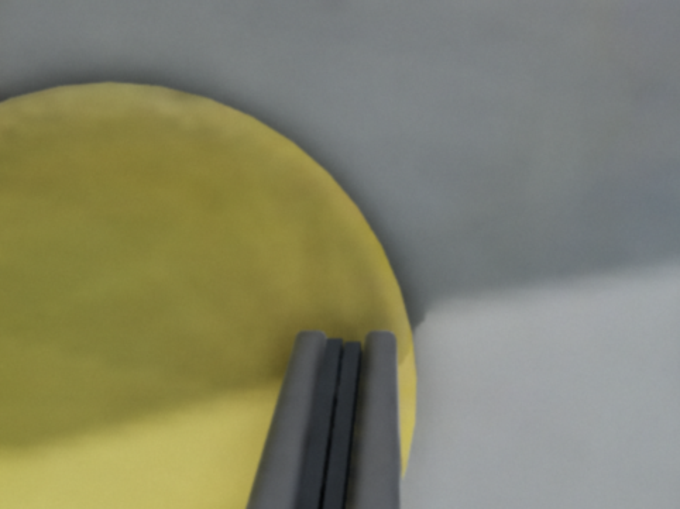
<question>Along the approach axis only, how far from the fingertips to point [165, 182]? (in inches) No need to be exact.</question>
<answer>About 1 in.</answer>
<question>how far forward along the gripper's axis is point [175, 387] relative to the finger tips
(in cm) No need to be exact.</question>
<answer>About 1 cm.</answer>
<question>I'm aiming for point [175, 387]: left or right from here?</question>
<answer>Left.</answer>
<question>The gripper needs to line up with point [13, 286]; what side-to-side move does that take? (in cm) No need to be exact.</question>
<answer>Left by 5 cm.</answer>
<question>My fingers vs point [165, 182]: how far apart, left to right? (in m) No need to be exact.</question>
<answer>Left by 0.03 m.</answer>
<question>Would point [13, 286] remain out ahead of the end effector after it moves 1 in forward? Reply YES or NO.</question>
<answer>NO.</answer>
